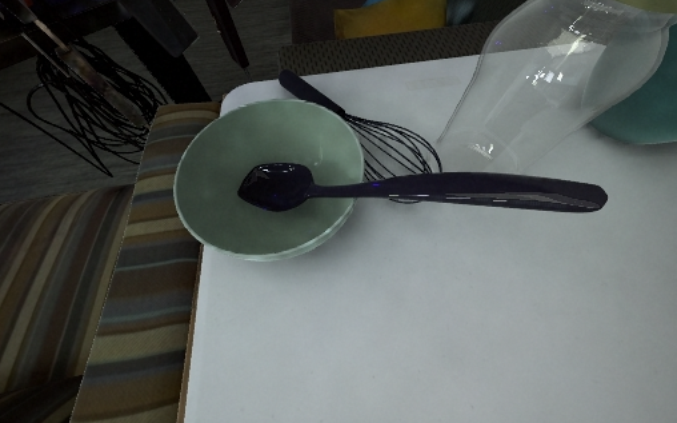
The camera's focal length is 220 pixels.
viewer distance to the spot at pixel (27, 296) = 17.3 inches.
range offset the black whisk seen at (291, 84) behind the black spoon seen at (277, 179) = 2.4 inches.
nearer to lens (the spot at pixel (552, 220) / the spot at pixel (92, 184)) = The spot at pixel (552, 220).
camera proximity the spot at pixel (27, 15) vs the spot at pixel (579, 420) = The spot at pixel (579, 420).
the spot at pixel (127, 171) depth estimate = 43.6 inches.
lens-to-spot at pixel (575, 387) distance = 6.8 inches.
dist the black whisk seen at (291, 84) to the black spoon seen at (277, 179) = 5.8 inches.
